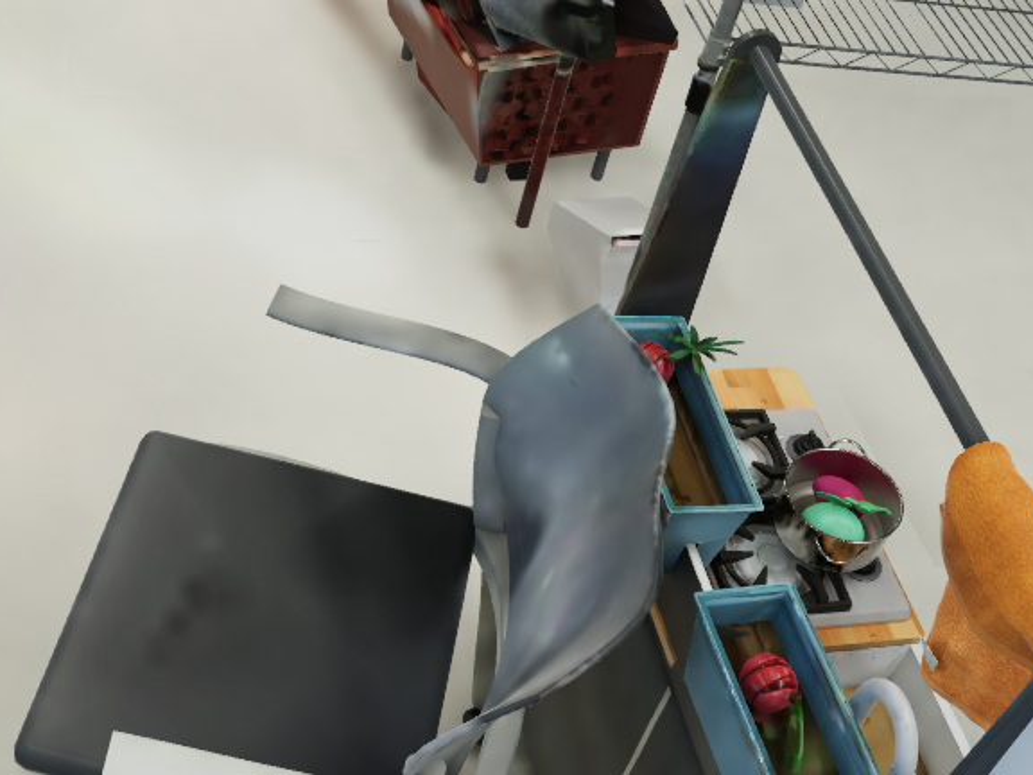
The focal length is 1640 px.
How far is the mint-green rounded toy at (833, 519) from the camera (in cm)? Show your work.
Physical span ≈ 6.4 cm
Edge pixels: (805, 509), (864, 531)
Apparent span = √((864 - 805)² + (531 - 509)²) = 63 px
Depth = focal length × physical span / apparent span = 1640 × 6.4 / 63 = 166.6 cm
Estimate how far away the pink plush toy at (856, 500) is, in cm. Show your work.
Physical span ≈ 8.9 cm
Edge pixels: (812, 484), (892, 513)
Apparent span = √((892 - 812)² + (513 - 484)²) = 85 px
Depth = focal length × physical span / apparent span = 1640 × 8.9 / 85 = 171.7 cm
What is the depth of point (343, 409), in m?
2.56
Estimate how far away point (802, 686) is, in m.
1.49
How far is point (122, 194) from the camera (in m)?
2.80
